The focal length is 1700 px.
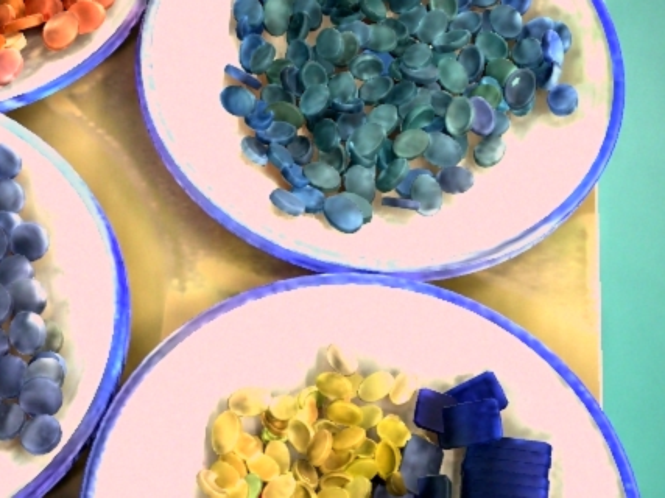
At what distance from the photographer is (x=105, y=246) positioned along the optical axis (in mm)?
684

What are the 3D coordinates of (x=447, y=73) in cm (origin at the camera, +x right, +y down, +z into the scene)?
(5.1, -7.7, 75.2)

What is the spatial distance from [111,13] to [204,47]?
45 millimetres

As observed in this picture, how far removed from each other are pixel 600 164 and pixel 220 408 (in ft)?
0.645

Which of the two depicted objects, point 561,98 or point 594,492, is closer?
point 594,492

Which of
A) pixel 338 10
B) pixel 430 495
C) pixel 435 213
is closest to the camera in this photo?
pixel 430 495

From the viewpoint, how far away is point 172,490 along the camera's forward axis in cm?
64.6

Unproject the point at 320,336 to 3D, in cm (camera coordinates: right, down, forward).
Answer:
(-0.5, 3.5, 68.2)

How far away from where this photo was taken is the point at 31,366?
0.651 m

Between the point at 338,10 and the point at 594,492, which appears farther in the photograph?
the point at 338,10

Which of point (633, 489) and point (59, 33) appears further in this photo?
point (59, 33)

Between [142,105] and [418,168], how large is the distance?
0.121 m

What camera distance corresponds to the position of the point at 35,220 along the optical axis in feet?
2.281

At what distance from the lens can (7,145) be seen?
695 millimetres

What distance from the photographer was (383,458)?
0.659 meters

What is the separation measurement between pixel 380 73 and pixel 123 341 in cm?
17.7

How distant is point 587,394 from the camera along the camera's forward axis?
2.204 feet

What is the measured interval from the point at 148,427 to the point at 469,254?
0.494 feet

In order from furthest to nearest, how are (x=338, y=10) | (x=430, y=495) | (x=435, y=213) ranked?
(x=338, y=10) > (x=435, y=213) > (x=430, y=495)

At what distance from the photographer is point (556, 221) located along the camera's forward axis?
2.334 feet

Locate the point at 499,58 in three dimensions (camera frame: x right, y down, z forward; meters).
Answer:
(0.074, -0.085, 0.756)

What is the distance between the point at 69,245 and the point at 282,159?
0.097 meters

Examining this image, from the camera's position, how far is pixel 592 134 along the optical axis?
0.736 m
